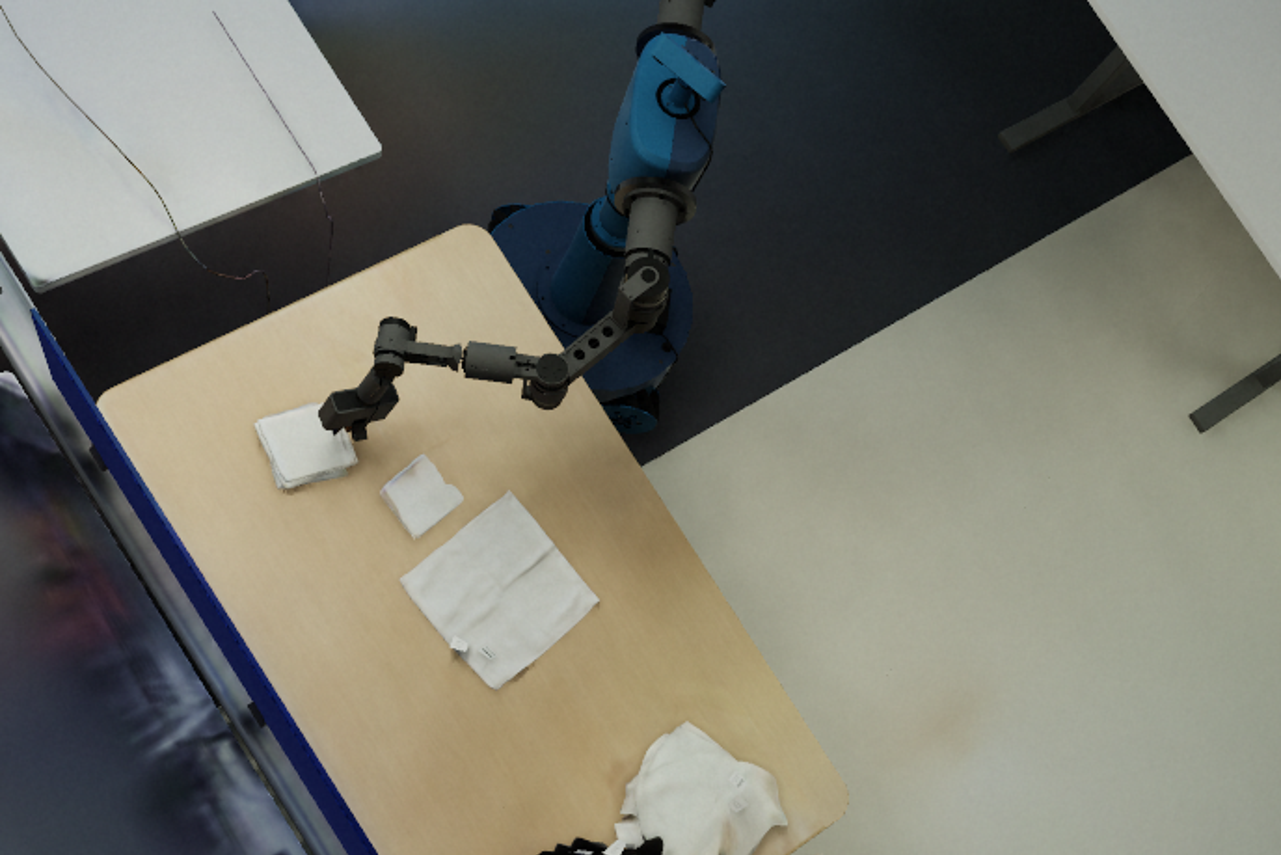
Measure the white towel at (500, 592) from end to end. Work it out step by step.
Physical span ≈ 30.6 cm
Opposite edges: (454, 536), (547, 650)
Span in pixels = √((547 - 454)² + (650 - 536)²) = 147 px
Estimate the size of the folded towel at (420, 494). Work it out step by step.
Physical span ≈ 13.1 cm
Opposite edges: (400, 471), (441, 519)
Span in pixels = √((441 - 400)² + (519 - 471)²) = 63 px
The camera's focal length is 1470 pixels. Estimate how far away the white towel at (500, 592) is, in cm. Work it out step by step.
Depth = focal length × physical span / span in pixels = 1470 × 30.6 / 147 = 306.0 cm
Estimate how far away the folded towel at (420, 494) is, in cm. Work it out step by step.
Depth = focal length × physical span / span in pixels = 1470 × 13.1 / 63 = 305.7 cm
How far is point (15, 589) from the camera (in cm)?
271.6
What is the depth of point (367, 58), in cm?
407.0
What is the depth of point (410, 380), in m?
3.108
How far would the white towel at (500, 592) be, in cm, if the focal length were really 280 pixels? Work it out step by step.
Depth = focal length × physical span / span in pixels = 280 × 30.6 / 147 = 58.3 cm
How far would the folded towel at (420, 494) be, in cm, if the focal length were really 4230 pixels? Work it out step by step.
Depth = focal length × physical span / span in pixels = 4230 × 13.1 / 63 = 879.6 cm
